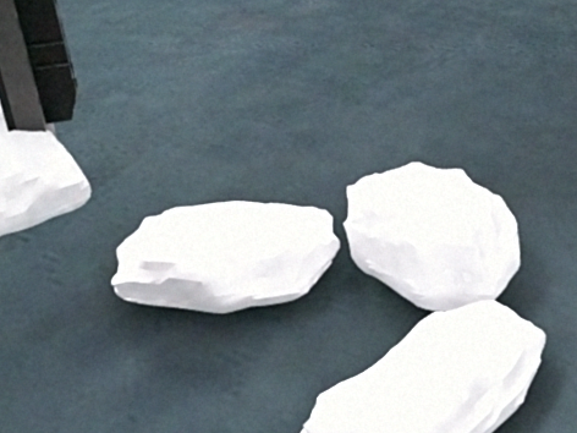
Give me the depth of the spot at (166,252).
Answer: around 20.7 centimeters
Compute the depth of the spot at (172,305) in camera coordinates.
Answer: around 20.7 centimeters
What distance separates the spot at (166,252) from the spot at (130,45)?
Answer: around 17.3 centimeters
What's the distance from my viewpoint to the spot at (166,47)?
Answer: around 35.5 centimeters
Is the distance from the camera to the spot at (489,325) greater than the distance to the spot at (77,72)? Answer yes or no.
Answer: no
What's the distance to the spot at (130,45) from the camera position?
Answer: around 35.9 centimeters
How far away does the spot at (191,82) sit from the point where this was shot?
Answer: around 32.4 centimeters
